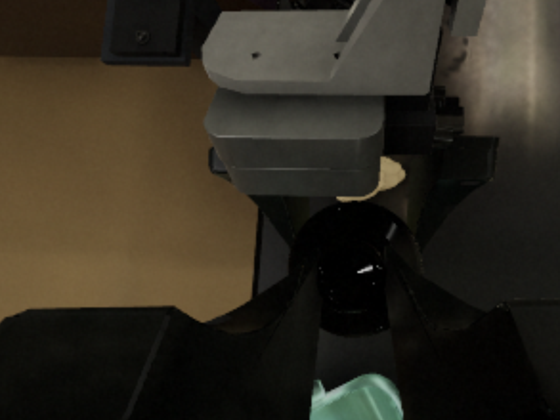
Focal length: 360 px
In camera coordinates, point (429, 142) has a depth of 8.4 centimetres.
From the lens, point (471, 167) is about 12.0 centimetres away.
Between point (557, 241) and point (220, 382), the lens is nearest to point (220, 382).
Going straight from point (471, 167) to point (429, 142) covers 5.0 centimetres.
From the viewpoint of this photo, point (50, 319) is 4.4 centimetres away.
